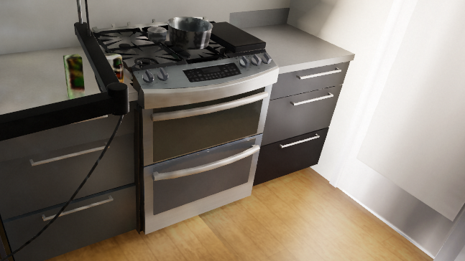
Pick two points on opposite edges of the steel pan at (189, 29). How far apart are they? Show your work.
True size: about 20.7 cm
Edge pixels: (168, 32), (210, 32)
Apparent size = 210 - 168 = 42 px
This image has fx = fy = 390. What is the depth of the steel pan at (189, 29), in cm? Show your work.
Depth = focal length * true size / apparent size = 390 * 20.7 / 42 = 192.2 cm
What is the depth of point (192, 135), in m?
1.98
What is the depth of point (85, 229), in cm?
201.3
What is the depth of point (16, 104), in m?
1.53
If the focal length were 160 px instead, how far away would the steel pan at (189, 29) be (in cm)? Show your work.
Depth = focal length * true size / apparent size = 160 * 20.7 / 42 = 78.9 cm
